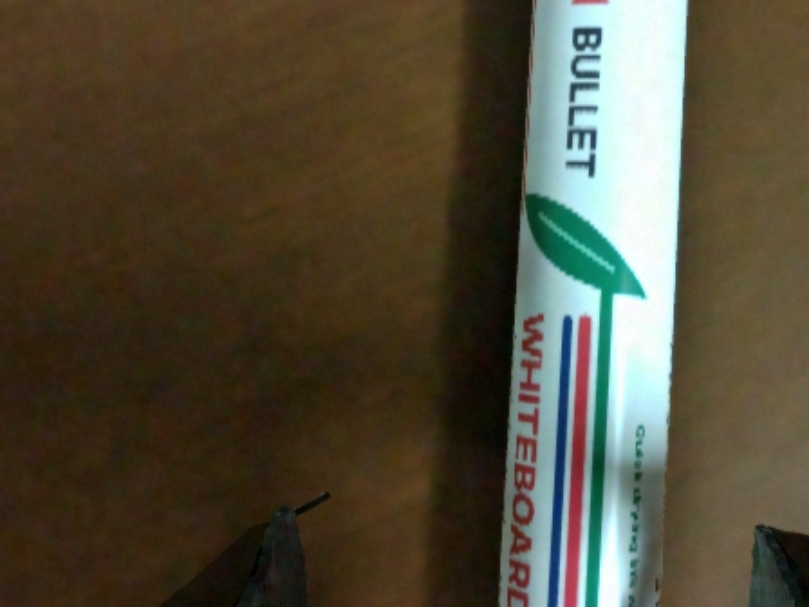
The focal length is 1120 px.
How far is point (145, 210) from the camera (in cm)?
11.9
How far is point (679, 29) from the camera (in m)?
0.108
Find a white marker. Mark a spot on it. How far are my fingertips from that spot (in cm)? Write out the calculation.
Where the fingertips would meet: at (535, 582), depth ≈ 10.0 cm
White marker: at (605, 499), depth ≈ 10.3 cm
Forward = object depth − fingertip depth = 10.3 − 10.0 = 0.3 cm
Right of the fingertips ≈ 0.6 cm
Down from the fingertips ≈ -0.7 cm
Straight-line distance = √(forward² + right² + down²) = √(0.3² + 0.6² + (-0.7)²) = 1.0 cm
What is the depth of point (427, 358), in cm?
11.9
